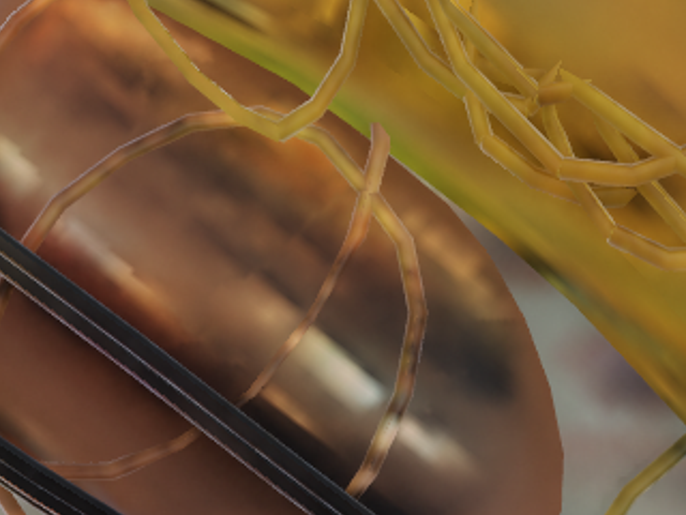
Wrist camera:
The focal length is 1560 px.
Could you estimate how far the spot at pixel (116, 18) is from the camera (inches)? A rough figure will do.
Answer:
Around 5 in.
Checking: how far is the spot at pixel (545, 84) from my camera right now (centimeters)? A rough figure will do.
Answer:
Around 11 cm.
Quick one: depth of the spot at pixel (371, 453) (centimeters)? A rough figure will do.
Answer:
Around 12 cm.
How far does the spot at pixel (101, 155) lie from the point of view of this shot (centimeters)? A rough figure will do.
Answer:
Around 12 cm.
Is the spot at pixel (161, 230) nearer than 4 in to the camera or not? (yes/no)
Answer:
No.
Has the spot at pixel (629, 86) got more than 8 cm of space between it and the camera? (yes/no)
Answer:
Yes.
